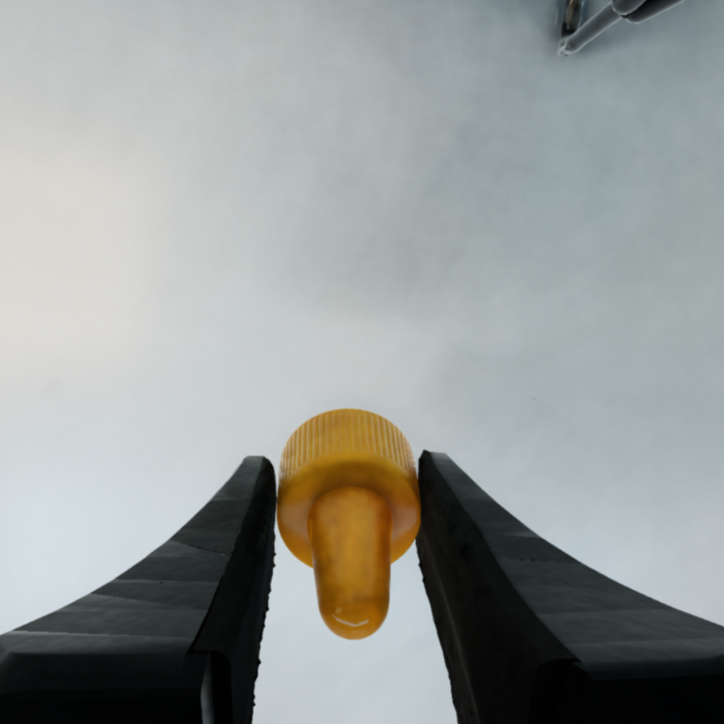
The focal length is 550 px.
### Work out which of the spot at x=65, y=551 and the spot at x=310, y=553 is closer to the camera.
the spot at x=310, y=553

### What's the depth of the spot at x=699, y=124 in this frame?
15 centimetres

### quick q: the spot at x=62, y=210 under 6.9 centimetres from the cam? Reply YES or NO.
NO

